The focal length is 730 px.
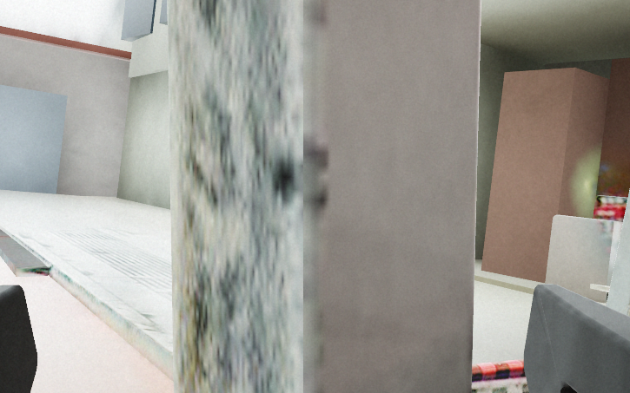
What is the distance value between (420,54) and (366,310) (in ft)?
0.10

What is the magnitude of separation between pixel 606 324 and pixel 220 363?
0.04 meters

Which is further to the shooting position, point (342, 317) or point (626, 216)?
point (626, 216)

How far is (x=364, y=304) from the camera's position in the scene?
0.08 metres

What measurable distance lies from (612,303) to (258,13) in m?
0.95

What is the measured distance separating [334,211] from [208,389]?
30 millimetres

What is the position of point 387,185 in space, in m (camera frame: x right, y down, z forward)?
(0.008, -0.001, 0.081)

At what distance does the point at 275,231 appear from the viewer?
0.08m

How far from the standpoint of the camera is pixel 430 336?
0.09 metres

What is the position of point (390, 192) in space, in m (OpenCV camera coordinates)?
(0.008, 0.000, 0.081)

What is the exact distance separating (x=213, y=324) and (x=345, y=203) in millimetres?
24

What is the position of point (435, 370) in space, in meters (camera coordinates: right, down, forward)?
(0.015, 0.021, 0.089)

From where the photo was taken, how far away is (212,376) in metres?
0.09

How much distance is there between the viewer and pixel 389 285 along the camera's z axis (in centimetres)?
8.3

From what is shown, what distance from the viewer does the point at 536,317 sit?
0.328 ft

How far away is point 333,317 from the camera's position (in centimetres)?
7.7

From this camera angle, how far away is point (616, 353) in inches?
2.95

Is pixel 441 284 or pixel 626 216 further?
pixel 626 216

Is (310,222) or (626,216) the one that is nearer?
(310,222)

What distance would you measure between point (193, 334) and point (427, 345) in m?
0.03

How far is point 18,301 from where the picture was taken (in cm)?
9.9
